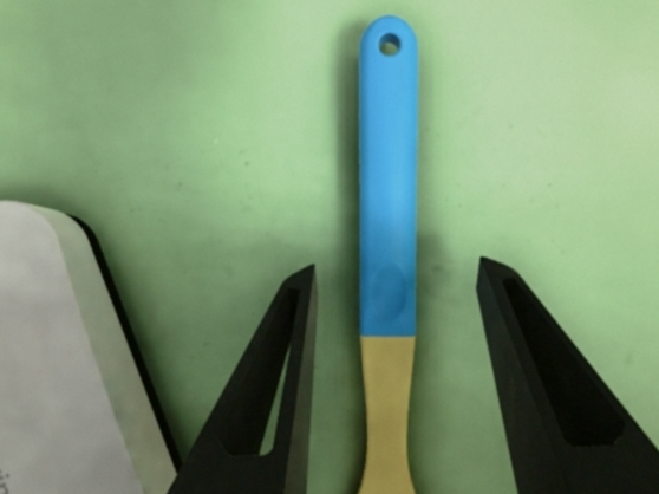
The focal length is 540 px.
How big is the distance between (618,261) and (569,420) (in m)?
0.064

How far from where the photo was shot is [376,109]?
4.82 inches

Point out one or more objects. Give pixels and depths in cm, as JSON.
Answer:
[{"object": "spoon", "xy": [396, 110], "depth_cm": 12.2}]

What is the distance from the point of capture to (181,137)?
0.478 ft

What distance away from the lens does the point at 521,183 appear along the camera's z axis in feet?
0.460

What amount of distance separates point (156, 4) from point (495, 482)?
15.8 cm

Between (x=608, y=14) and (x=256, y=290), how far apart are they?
0.117 metres

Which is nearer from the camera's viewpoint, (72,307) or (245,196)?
(72,307)

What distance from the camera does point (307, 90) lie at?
142 millimetres

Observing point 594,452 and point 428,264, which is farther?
point 428,264

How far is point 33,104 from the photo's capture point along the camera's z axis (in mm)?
148

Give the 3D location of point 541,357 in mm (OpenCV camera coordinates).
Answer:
(40, 21, 102)

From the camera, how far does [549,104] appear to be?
138 millimetres

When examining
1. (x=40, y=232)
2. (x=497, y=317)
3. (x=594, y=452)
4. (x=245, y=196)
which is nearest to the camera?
(x=594, y=452)

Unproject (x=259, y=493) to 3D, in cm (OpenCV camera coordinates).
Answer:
(-0.9, 3.2, 7.0)

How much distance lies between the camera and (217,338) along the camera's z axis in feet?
0.488

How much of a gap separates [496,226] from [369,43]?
0.058 metres

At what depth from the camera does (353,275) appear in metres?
0.145
